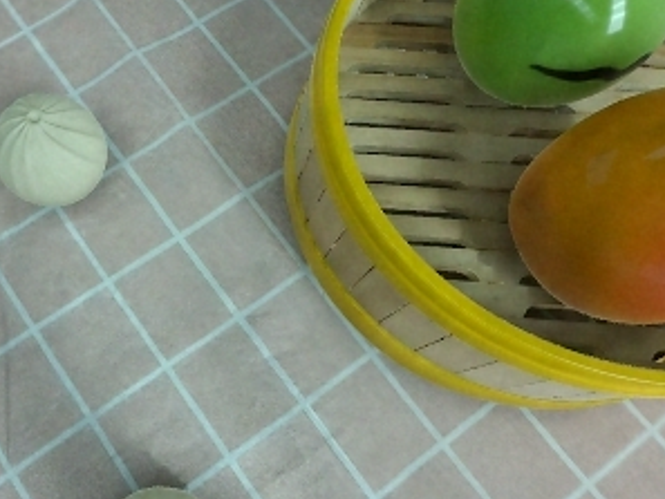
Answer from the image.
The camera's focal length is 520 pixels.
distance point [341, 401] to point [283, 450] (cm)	3.3
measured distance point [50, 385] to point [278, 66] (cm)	19.7
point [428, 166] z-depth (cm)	25.3
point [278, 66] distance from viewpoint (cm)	28.5
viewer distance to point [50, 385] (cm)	19.7
